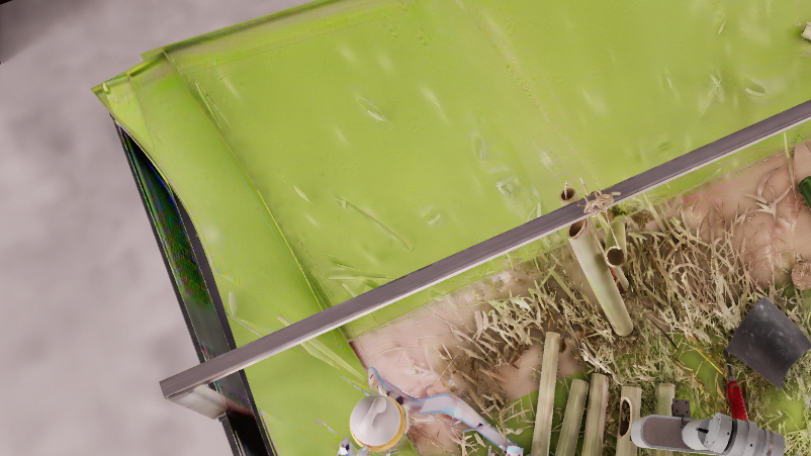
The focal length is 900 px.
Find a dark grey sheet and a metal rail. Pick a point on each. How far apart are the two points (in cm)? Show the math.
Dark grey sheet: at (771, 354), depth ≈ 158.9 cm
Metal rail: at (184, 380), depth ≈ 124.2 cm
Offset in the image plane ≈ 90.8 cm
Depth offset = 158.9 − 124.2 = 34.7 cm
Straight-line distance = √(offset in the image plane² + depth offset²) = √(90.8² + 34.7²) = 97.2 cm
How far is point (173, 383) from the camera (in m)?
1.24
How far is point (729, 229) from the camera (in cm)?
168.5
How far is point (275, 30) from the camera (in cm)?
175.2
